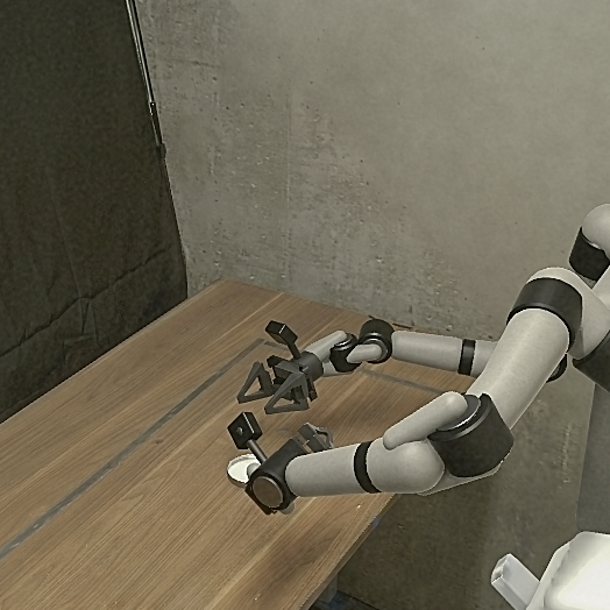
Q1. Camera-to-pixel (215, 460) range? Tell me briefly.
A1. Somewhere near 1.92 m.

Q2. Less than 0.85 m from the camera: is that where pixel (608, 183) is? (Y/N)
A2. N

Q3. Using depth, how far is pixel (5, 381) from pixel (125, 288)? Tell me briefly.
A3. About 0.41 m.

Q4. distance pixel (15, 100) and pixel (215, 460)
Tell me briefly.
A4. Best guess: 0.82 m.

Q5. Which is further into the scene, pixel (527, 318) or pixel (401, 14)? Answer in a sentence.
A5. It's pixel (401, 14).

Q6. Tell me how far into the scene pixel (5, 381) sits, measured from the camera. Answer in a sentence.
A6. It's roughly 2.12 m from the lens.

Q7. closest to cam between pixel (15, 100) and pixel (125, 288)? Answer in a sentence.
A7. That would be pixel (15, 100).

